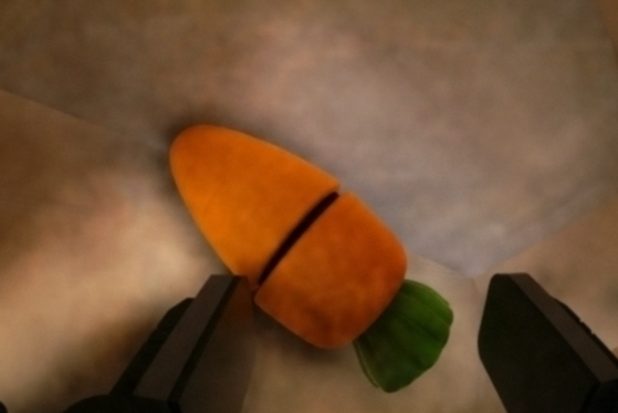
- Say the move that gets the fingers lined up with point (x=46, y=197). Give it in millimeters.
- left: 77mm; up: 27mm
- Side of point (x=464, y=286) with respect to the end effector: left or right?
- right
- In order to align with point (x=31, y=152), should the arm translate left or right?
- left
- In the wrist camera image, does the gripper need to move up or down to point straight at point (x=31, y=152)?
- up
- In the direction the gripper is pointing, how far off is point (x=464, y=286)? Give it in millimeters.
- 123mm
